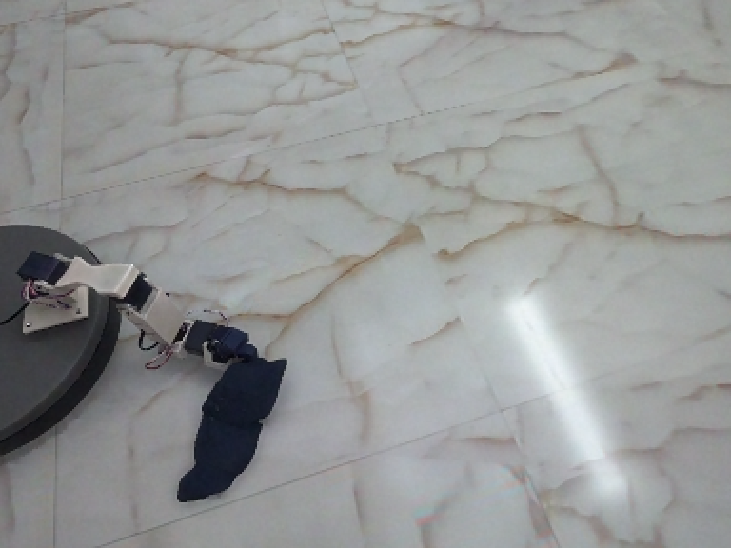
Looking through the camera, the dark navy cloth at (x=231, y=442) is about 66 cm away.
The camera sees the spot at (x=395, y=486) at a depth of 64 cm.
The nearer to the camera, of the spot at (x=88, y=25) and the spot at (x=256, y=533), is the spot at (x=256, y=533).
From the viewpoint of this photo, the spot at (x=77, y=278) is 60 cm away.
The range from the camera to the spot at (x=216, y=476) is 65 cm.
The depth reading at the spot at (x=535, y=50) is 108 cm.
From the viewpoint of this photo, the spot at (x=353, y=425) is 69 cm away.
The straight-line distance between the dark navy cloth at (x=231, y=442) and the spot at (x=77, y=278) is 28 cm.
